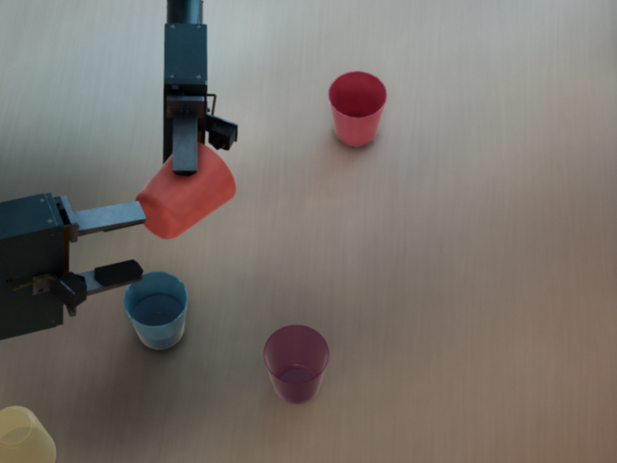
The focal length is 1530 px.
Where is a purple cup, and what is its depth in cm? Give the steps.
Position in the image: (298, 366)
Endpoints: (282, 398), (305, 325)
Size in pixels = sqrt((305 - 282)^2 + (398 - 325)^2) = 77 px
Physical size: about 9.4 cm
Distance = focal length * physical size / size in pixels = 1530 * 9.4 / 77 = 186.8 cm
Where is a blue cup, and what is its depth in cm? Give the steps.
Position in the image: (166, 304)
Endpoints: (132, 322), (187, 295)
Size in pixels = sqrt((187 - 132)^2 + (322 - 295)^2) = 61 px
Physical size: about 7.7 cm
Distance = focal length * physical size / size in pixels = 1530 * 7.7 / 61 = 193.1 cm
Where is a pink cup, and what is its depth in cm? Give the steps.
Position in the image: (349, 90)
Endpoints: (352, 71), (367, 143)
Size in pixels = sqrt((367 - 352)^2 + (143 - 71)^2) = 74 px
Physical size: about 9.9 cm
Distance = focal length * physical size / size in pixels = 1530 * 9.9 / 74 = 204.7 cm
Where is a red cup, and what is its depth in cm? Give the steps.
Position in the image: (173, 197)
Endpoints: (163, 164), (202, 219)
Size in pixels = sqrt((202 - 163)^2 + (219 - 164)^2) = 67 px
Physical size: about 6.8 cm
Distance = focal length * physical size / size in pixels = 1530 * 6.8 / 67 = 155.3 cm
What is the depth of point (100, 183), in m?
2.04
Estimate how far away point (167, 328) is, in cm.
183.5
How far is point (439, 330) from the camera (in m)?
1.90
